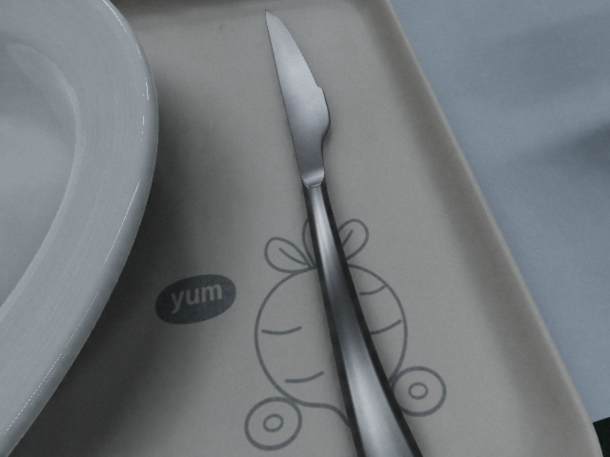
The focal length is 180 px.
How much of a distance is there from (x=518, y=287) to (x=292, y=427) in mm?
87

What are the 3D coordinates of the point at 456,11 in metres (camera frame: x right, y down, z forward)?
(0.099, -0.142, 0.120)

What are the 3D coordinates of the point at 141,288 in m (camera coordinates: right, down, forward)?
(-0.065, 0.024, 0.072)

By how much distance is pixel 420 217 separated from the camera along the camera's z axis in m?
0.078

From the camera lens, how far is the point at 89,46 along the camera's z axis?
0.201 feet

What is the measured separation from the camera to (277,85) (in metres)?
0.098

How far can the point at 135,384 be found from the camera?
64mm

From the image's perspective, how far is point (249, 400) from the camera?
0.205 feet

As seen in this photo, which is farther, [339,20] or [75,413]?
[339,20]

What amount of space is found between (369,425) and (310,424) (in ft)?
0.065

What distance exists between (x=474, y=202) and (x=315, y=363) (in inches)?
3.25

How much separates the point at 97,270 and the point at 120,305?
4.7cm

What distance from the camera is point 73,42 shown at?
0.063 m

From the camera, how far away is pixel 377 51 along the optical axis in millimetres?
102

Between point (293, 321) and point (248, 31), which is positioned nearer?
point (293, 321)

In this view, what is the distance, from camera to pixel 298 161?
8.1cm

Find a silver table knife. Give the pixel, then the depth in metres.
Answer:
[382, 423], 0.054 metres

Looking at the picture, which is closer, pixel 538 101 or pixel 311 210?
pixel 311 210
